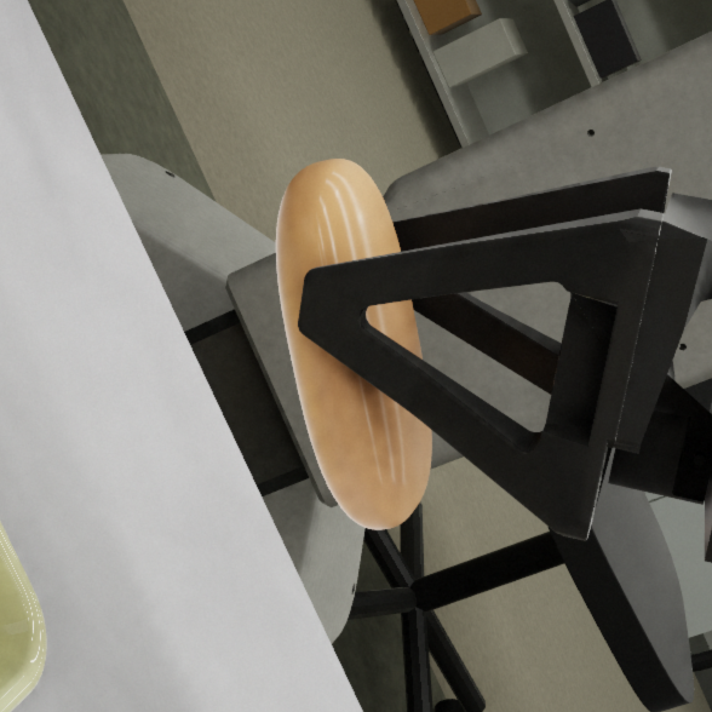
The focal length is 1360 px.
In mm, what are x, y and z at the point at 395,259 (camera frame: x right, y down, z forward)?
(8, -21, 292)

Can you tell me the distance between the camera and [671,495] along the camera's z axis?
30.6 centimetres

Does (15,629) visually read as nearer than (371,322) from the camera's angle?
No

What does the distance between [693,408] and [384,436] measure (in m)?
0.071

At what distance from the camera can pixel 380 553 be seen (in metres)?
2.135

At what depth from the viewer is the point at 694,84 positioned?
77.0 cm

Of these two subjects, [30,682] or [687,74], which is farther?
[687,74]

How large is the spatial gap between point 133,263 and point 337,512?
0.597 m

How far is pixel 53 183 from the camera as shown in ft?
1.804

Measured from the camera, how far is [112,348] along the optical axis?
54.1 centimetres

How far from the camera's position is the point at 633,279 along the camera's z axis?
26.3cm

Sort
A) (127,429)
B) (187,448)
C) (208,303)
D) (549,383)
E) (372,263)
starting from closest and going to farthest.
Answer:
(372,263) < (549,383) < (127,429) < (187,448) < (208,303)

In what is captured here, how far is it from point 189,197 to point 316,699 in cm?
71.4

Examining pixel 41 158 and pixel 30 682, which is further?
pixel 41 158

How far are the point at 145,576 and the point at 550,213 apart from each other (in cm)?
22.9

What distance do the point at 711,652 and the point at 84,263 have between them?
5.904 ft

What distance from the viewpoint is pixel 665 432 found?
301 millimetres

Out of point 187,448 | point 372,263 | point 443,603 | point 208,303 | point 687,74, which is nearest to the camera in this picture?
point 372,263

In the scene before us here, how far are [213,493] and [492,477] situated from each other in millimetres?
301

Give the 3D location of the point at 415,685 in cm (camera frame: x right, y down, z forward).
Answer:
(9.1, 50.2, 206.3)

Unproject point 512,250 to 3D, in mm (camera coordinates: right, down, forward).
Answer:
(32, -22, 277)

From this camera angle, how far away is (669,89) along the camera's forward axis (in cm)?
77.4

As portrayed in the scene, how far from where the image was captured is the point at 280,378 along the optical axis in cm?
86.7
